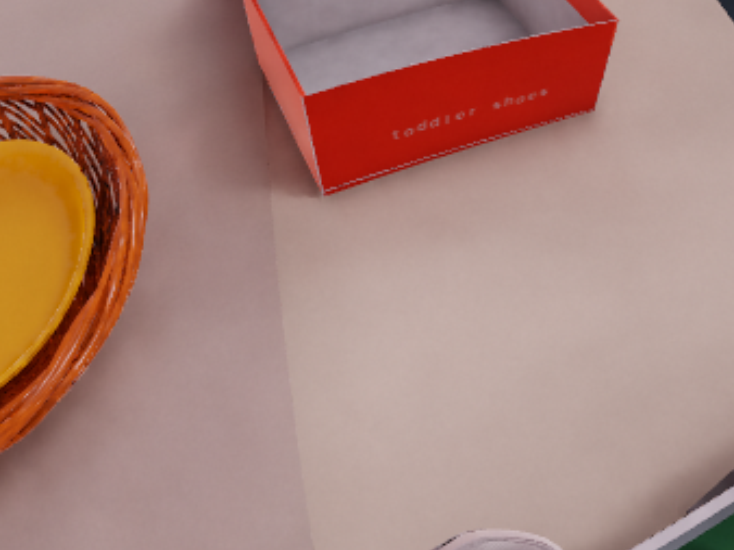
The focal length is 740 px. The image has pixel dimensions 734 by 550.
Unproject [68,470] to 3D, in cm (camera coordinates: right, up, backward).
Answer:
(-16.9, -10.5, -37.9)

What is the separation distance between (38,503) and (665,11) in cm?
59.8

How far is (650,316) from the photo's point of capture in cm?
40.6

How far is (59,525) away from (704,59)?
564 mm

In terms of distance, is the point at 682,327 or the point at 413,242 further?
the point at 413,242

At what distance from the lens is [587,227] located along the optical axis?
445mm

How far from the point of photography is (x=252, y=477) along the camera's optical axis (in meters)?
0.370

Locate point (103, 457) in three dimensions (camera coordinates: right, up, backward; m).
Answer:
(-0.148, -0.097, -0.382)

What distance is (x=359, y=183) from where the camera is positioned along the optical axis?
0.474 metres

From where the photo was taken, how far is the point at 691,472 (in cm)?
35.1

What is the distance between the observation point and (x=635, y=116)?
0.499 metres

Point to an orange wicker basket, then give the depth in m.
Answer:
[100, 303], 0.354 m

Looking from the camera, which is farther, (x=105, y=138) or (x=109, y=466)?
(x=105, y=138)

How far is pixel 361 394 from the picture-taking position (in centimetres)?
39.3

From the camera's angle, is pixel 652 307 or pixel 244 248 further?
pixel 244 248

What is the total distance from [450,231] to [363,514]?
0.598ft

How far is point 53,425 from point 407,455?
20.6 centimetres

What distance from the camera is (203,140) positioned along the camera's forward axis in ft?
1.674
